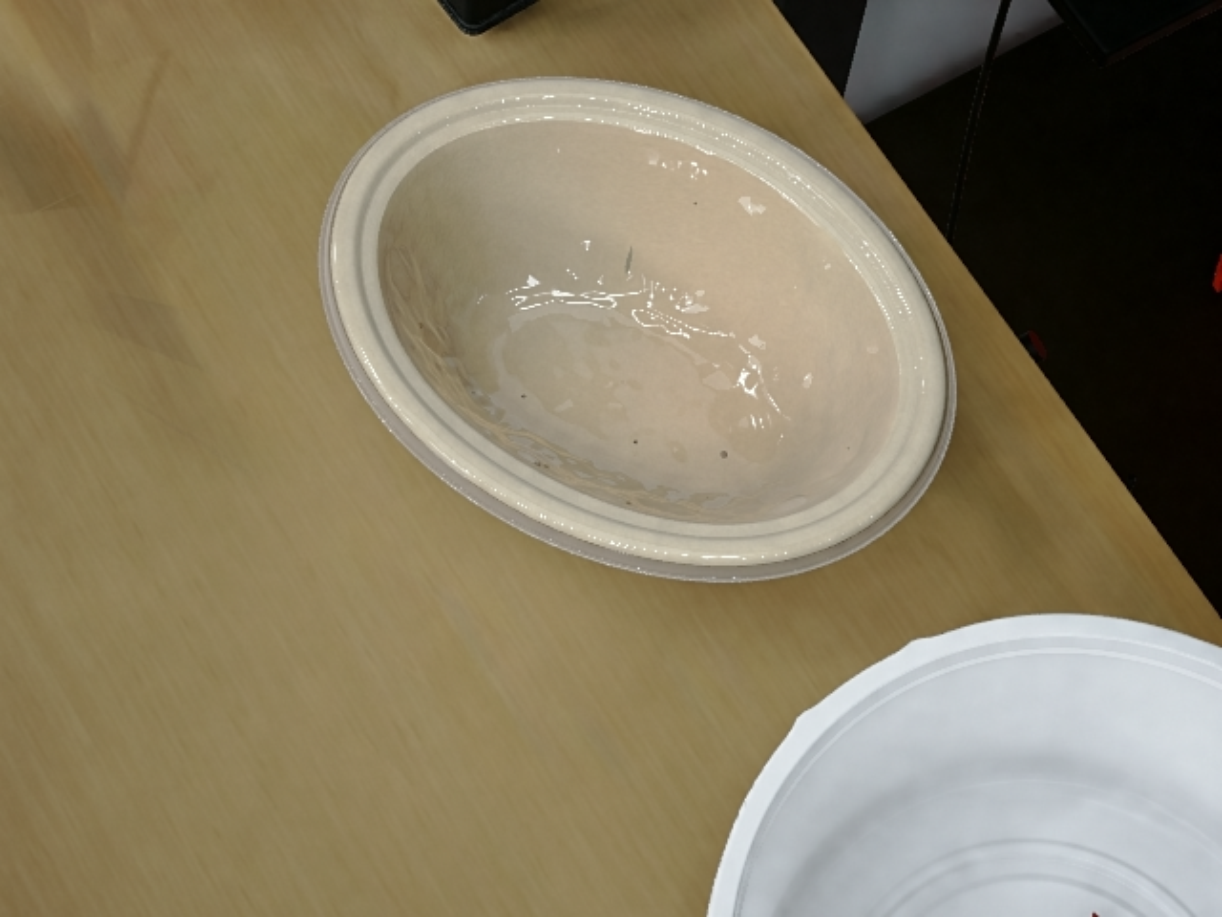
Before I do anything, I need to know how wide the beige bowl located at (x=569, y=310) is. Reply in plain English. 22.3 cm or so.
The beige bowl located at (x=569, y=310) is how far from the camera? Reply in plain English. Roughly 102.8 cm.
